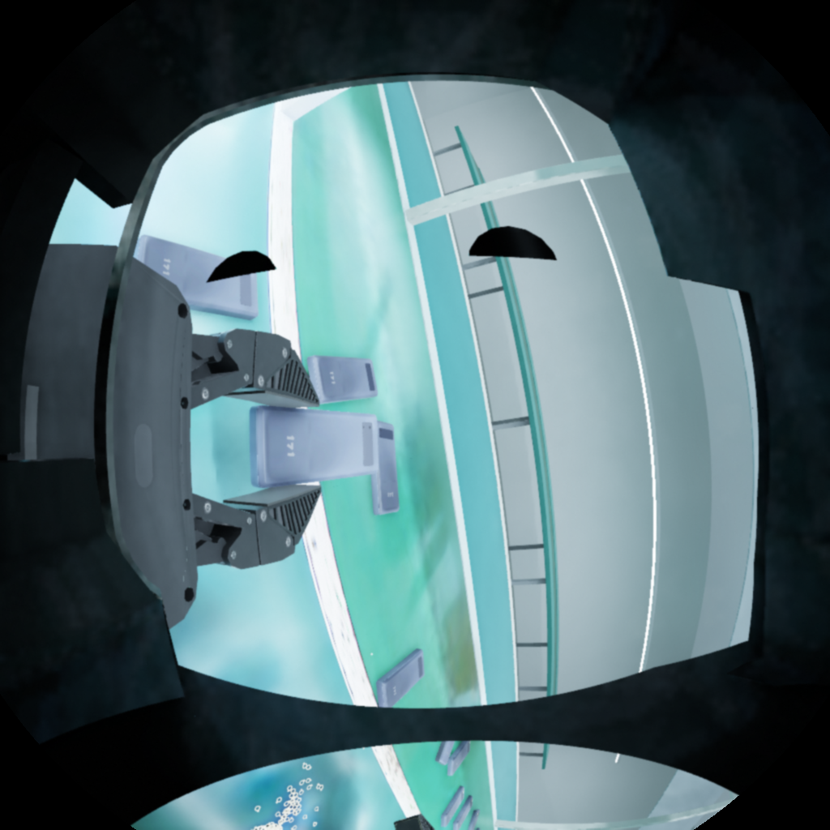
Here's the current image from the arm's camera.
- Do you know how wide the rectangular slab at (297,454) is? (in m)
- 0.047 m
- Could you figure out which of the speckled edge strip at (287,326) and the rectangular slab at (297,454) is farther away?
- The speckled edge strip
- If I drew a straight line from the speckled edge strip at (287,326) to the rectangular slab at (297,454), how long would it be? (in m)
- 0.153 m
